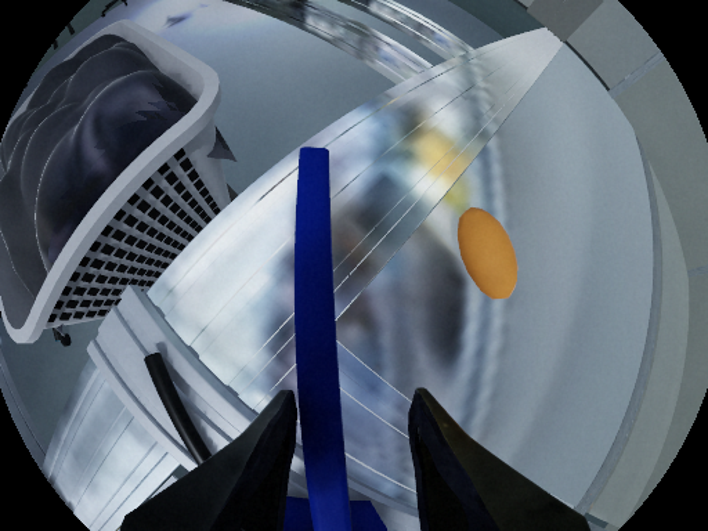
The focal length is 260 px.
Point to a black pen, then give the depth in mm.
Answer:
(181, 416), 94 mm

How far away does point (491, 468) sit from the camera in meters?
0.042

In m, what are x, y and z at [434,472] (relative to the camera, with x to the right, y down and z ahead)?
(0.029, 0.073, 0.068)

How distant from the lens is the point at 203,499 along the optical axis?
31 millimetres

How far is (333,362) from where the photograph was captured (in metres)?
0.102

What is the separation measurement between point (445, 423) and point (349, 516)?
0.237 ft

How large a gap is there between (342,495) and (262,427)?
58mm

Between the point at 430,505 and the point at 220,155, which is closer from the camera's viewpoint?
the point at 430,505

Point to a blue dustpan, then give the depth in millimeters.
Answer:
[314, 292], 111 millimeters

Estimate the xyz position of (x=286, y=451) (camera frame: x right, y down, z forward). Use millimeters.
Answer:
(-24, 68, 75)

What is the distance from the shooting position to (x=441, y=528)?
0.051 meters

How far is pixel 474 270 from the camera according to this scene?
132 millimetres

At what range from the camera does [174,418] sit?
0.299ft

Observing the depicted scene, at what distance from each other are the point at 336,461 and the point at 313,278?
0.267ft

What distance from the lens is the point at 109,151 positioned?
5.01 inches

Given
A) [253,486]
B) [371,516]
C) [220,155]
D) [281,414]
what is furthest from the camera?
[220,155]

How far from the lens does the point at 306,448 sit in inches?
3.41

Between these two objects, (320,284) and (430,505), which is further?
(320,284)
